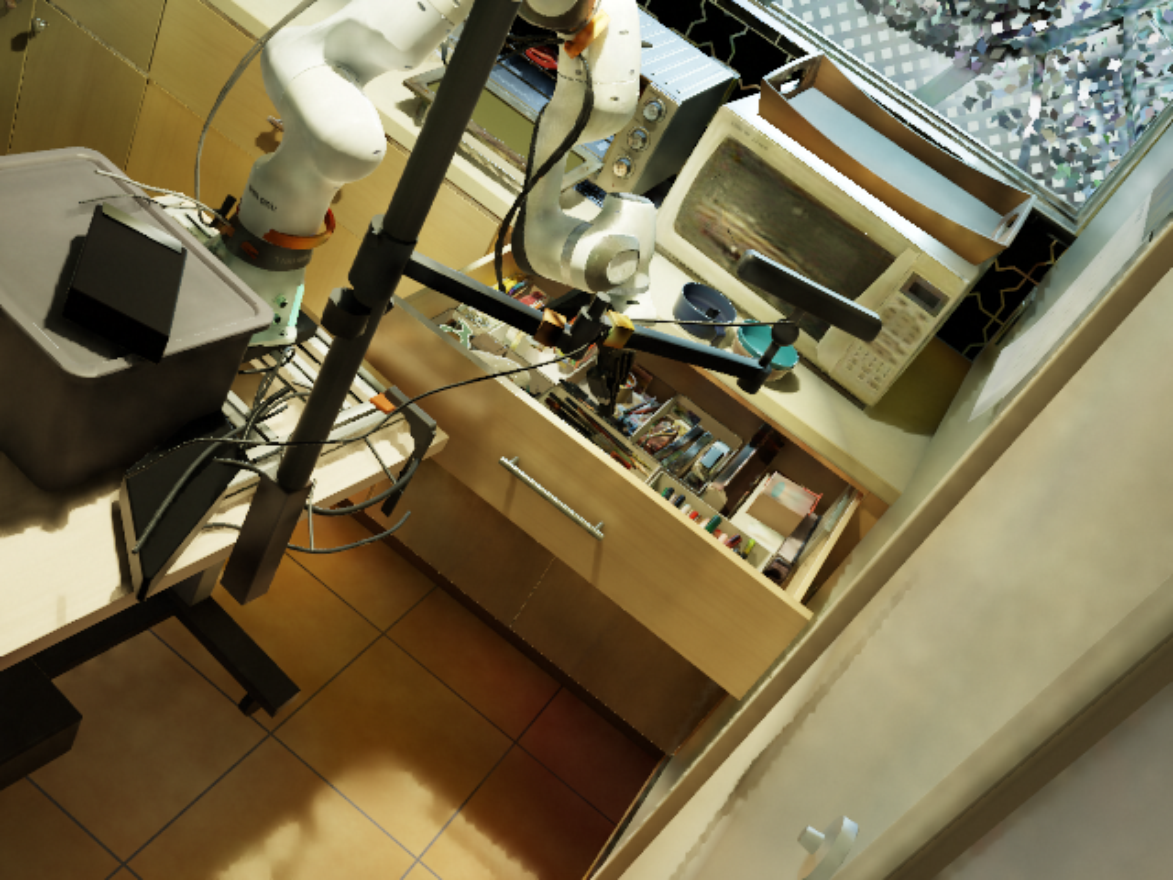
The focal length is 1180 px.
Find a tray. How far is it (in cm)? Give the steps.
Position in the image: (955, 198)
Edges: (771, 72), (1015, 238)
Size in pixels = √((1015 − 771)² + (238 − 72)²) = 295 px
Real size ≈ 50.9 cm
Depth = focal length × real size ÷ size in pixels = 1180 × 50.9 ÷ 295 = 203.6 cm
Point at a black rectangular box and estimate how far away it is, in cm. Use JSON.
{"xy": [145, 272], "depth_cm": 134.7}
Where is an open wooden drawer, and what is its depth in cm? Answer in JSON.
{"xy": [523, 464], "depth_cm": 179.8}
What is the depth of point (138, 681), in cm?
214.4
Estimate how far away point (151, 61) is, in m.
2.31
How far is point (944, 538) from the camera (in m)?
1.36
